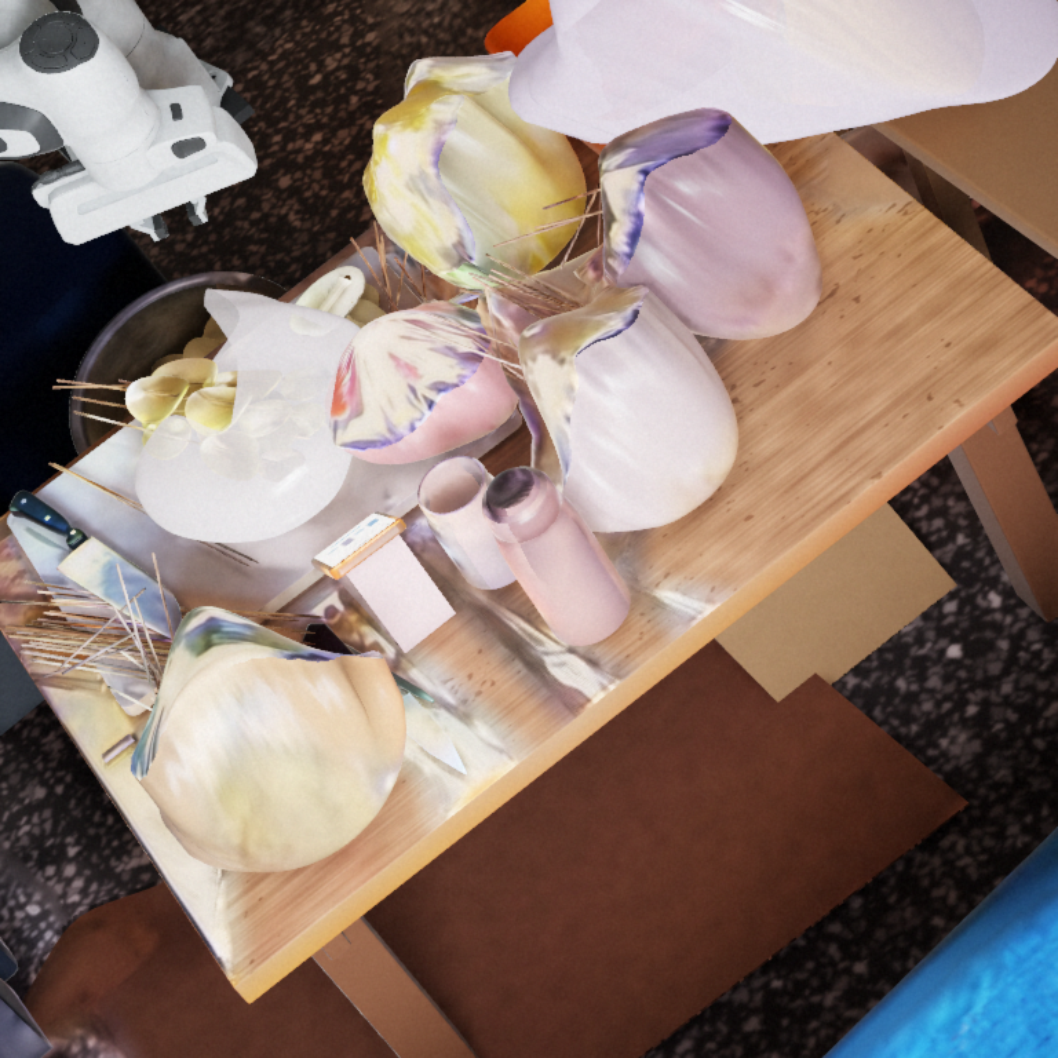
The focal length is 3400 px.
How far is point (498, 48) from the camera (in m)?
3.261
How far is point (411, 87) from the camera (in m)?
3.142
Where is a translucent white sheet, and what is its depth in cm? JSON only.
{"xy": [277, 412], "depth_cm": 305.6}
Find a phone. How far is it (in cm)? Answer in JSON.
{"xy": [338, 553], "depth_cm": 292.9}
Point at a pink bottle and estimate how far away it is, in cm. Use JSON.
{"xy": [520, 496], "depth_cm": 275.0}
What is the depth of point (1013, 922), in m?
2.511
